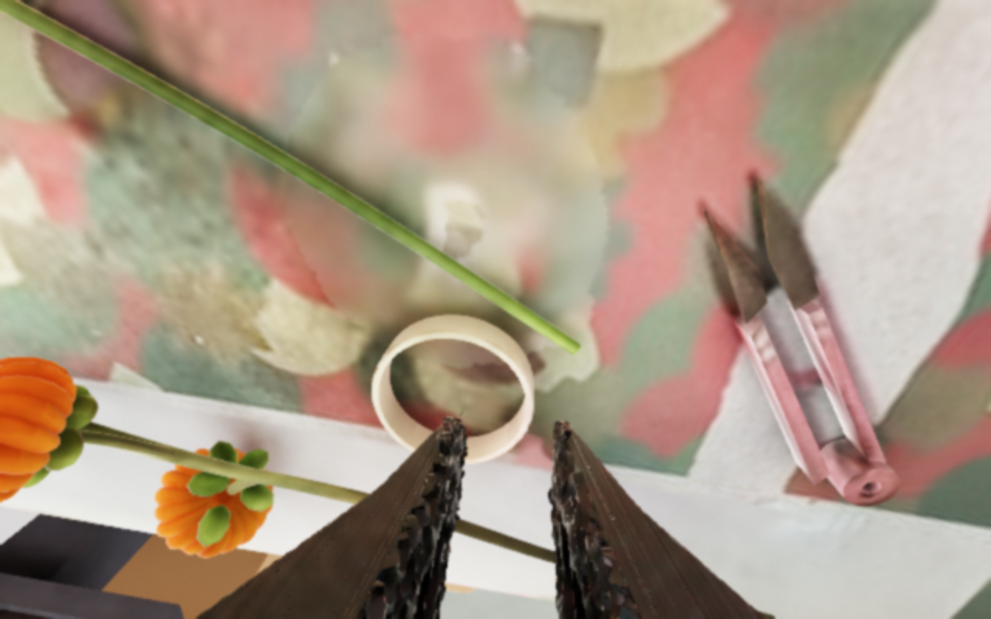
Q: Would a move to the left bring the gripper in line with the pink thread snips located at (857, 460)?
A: Nope.
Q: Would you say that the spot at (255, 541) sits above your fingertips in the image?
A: Nope.
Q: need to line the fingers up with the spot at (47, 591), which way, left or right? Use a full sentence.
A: To bring the tool in line with the spot at (47, 591), nudge it left.
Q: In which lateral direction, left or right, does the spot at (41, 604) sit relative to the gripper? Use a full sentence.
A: To reach the spot at (41, 604), the hand has to go left.
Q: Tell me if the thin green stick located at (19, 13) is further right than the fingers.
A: Nope.
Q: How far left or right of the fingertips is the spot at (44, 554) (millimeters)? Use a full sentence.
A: In the left-right direction, the spot at (44, 554) is displaced from the claw by 264 millimeters to the left.
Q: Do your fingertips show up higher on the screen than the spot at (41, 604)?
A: Yep.
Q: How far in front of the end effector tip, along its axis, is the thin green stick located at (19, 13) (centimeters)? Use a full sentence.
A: The forward offset of the thin green stick located at (19, 13) from the gripper's fingertips along the tool axis is 3.3 centimeters.
